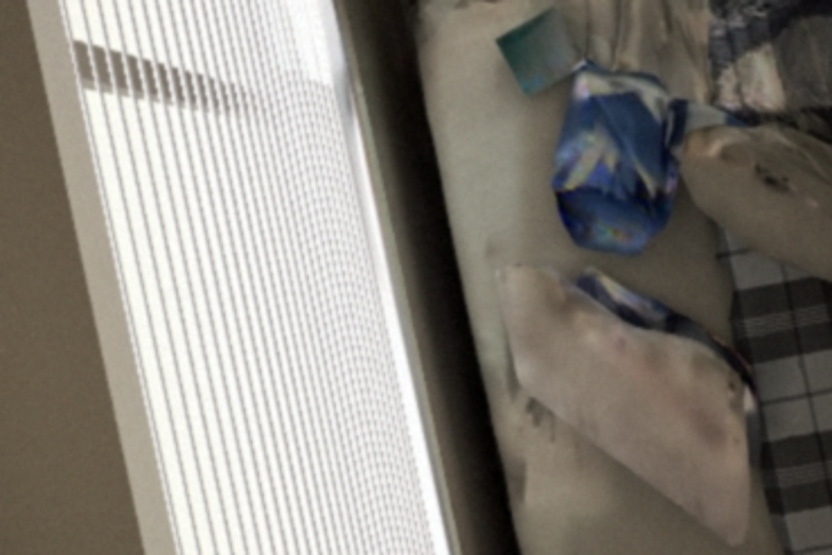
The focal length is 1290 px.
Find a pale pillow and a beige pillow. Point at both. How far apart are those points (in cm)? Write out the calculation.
Pale pillow: at (630, 413), depth ≈ 230.3 cm
Beige pillow: at (783, 174), depth ≈ 223.0 cm
Offset across the image ≈ 49.9 cm
Depth offset = 230.3 - 223.0 = 7.3 cm
Distance = √(offset across the image² + depth offset²) = √(49.9² + 7.3²) = 50.4 cm
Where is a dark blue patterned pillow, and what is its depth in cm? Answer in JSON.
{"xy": [641, 312], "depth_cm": 240.8}
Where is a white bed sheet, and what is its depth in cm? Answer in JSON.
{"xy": [630, 12], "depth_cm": 243.9}
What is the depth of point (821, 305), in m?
2.43
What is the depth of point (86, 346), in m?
1.07
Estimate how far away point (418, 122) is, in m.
2.98
